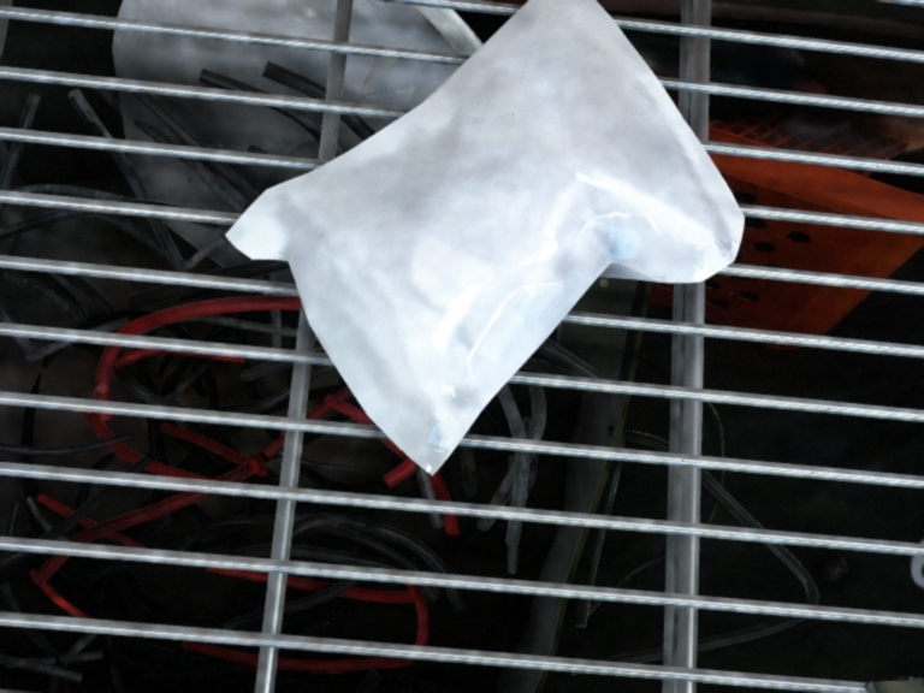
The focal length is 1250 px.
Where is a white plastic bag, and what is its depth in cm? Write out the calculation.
Position in the image: (451, 262)
Edge pixels: (325, 351), (672, 101)
Apparent size = sqrt((672 - 325)^2 + (351 - 101)^2) = 428 px
Physical size ≈ 12.0 cm
Depth = focal length * physical size / apparent size = 1250 * 12.0 / 428 = 35.0 cm
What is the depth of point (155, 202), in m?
0.487
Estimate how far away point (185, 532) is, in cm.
54.4
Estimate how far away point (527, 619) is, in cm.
55.4
